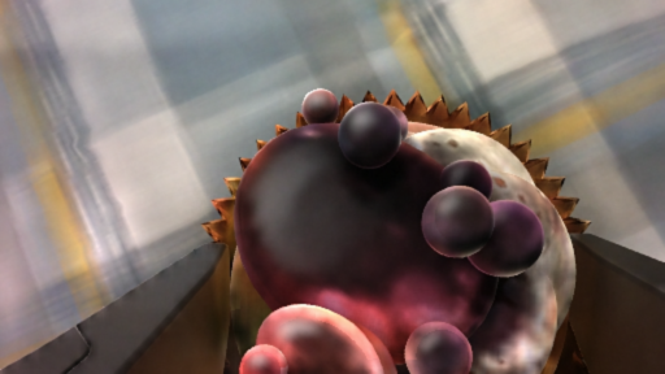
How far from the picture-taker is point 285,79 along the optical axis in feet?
0.494

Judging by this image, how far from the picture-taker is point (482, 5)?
0.154 meters

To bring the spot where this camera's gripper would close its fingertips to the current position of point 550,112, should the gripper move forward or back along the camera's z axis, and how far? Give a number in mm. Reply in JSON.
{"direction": "forward", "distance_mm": 39}

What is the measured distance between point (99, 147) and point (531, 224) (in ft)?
0.352

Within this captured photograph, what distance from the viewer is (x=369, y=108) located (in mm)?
79

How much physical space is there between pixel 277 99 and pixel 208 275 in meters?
0.068

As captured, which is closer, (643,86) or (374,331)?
(374,331)

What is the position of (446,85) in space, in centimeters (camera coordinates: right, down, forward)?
(2.7, -2.4, 15.0)

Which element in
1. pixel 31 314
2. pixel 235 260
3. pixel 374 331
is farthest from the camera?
pixel 31 314

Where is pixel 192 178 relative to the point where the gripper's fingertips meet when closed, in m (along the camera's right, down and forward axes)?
(-0.041, -0.016, 0.036)

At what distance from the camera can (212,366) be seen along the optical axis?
93 millimetres

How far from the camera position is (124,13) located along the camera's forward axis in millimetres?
154

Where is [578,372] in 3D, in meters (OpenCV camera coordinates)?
(0.040, 0.030, 0.104)

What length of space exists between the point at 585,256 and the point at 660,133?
0.064 meters

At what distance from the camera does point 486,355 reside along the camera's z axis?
0.084 meters

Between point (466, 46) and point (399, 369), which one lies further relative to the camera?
point (466, 46)

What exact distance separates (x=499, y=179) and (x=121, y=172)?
9.1 centimetres

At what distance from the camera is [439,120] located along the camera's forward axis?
0.113 m

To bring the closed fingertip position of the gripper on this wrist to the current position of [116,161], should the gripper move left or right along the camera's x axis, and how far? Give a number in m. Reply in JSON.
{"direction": "left", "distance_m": 0.058}

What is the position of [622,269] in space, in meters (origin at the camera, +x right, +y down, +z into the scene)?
(0.040, 0.011, 0.089)

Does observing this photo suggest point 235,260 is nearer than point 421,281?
No

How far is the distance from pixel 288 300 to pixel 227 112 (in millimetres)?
80

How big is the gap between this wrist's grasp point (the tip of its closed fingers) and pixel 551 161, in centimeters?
5.9

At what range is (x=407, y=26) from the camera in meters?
0.153

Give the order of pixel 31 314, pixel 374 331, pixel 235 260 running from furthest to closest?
1. pixel 31 314
2. pixel 235 260
3. pixel 374 331

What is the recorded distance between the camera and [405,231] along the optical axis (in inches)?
3.22
